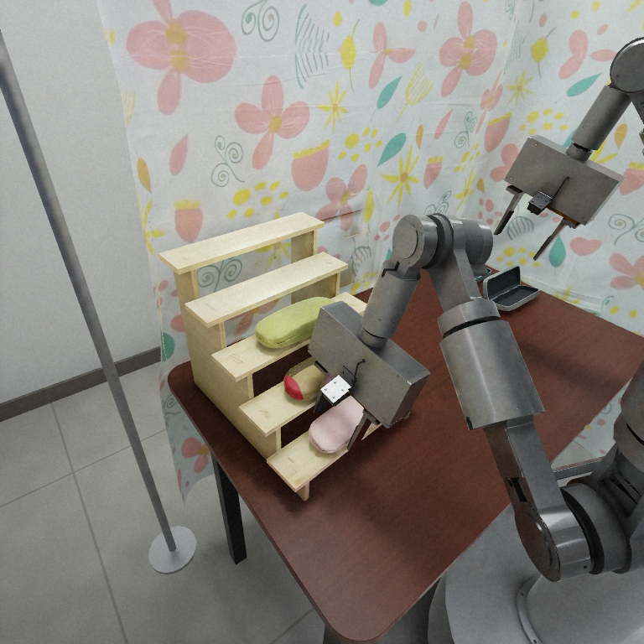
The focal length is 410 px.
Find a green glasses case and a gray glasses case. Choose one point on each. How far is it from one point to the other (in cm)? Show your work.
Green glasses case: pixel (288, 327), depth: about 64.2 cm
Gray glasses case: pixel (516, 294), depth: about 115.2 cm
Gap across the image: about 60.4 cm
Depth gap = 115.2 - 64.2 = 51.0 cm
Distance = sqrt(gap across the image^2 + depth gap^2) = sqrt(60.4^2 + 51.0^2) = 79.1 cm
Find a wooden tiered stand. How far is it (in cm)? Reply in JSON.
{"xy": [215, 373], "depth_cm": 71.4}
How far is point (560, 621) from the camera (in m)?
0.808
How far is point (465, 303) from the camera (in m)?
0.411
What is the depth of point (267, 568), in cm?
123.9
